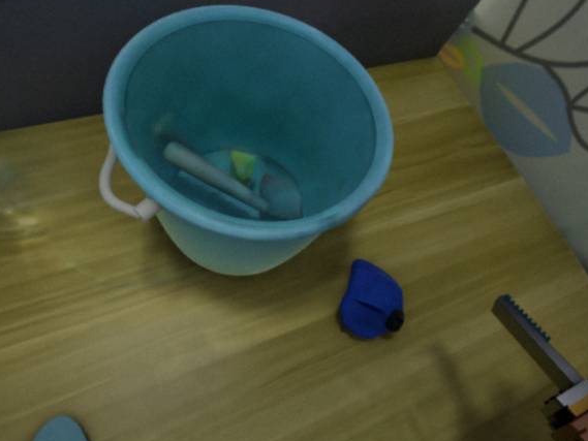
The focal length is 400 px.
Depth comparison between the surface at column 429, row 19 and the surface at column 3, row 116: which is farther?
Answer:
The surface at column 429, row 19
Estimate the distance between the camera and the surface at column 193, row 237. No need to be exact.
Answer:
~31 centimetres
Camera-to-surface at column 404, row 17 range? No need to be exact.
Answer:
~54 centimetres
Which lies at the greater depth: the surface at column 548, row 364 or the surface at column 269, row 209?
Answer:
The surface at column 269, row 209
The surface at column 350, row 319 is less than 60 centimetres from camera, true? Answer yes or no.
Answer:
Yes
